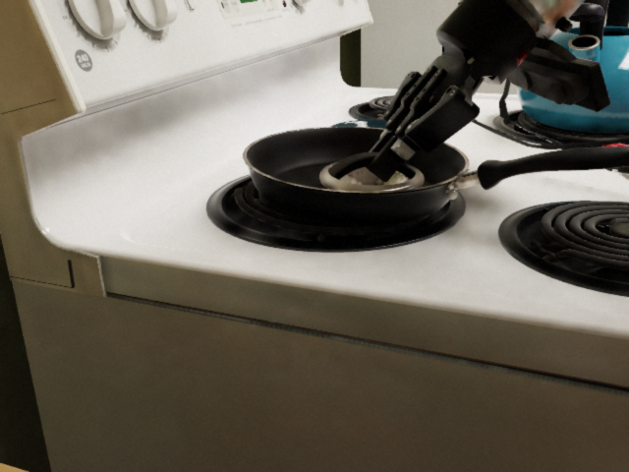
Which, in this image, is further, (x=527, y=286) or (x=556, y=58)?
(x=556, y=58)

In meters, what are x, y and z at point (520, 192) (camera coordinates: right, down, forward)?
(0.203, -0.043, 0.655)

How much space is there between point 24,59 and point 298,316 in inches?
10.74

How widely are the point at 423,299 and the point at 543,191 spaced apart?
279 millimetres

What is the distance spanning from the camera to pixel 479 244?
1.762ft

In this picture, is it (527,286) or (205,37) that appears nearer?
(527,286)

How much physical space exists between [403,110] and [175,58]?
0.698 ft

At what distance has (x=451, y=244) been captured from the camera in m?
0.54

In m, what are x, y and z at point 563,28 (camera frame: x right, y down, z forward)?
(0.206, -0.172, 0.548)

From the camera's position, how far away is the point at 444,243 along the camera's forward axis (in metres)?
0.54

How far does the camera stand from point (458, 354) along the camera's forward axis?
1.454 feet

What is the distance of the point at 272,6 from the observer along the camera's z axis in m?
0.80

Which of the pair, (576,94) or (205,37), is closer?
(576,94)

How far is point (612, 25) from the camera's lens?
89.8 centimetres

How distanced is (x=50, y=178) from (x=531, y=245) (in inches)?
15.68

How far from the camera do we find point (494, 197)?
642 millimetres

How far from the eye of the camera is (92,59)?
0.51m

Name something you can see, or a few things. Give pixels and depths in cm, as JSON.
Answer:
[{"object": "black frying pan", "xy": [272, 161], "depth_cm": 66.4}]
